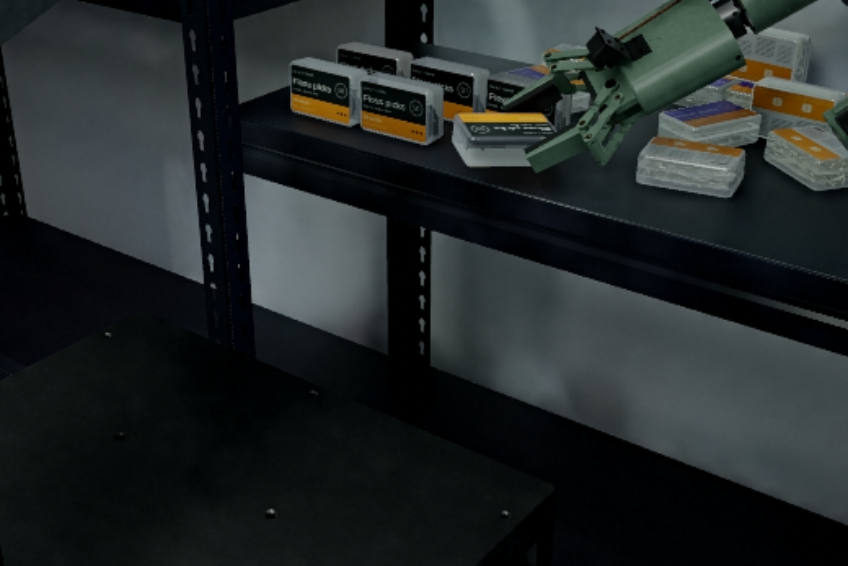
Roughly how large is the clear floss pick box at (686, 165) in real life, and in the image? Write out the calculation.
Real size ≈ 9.5 cm
Edges: (637, 158), (743, 174)
Apparent size = sqrt((743 - 637)^2 + (174 - 158)^2) = 107 px
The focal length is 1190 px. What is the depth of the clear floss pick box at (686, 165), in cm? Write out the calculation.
Distance = focal length * real size / apparent size = 1190 * 9.5 / 107 = 105.7 cm
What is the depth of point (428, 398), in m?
1.65
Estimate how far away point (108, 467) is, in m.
1.05
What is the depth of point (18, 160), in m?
2.21
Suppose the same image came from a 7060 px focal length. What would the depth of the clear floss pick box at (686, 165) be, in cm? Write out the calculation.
Distance = focal length * real size / apparent size = 7060 * 9.5 / 107 = 626.8 cm
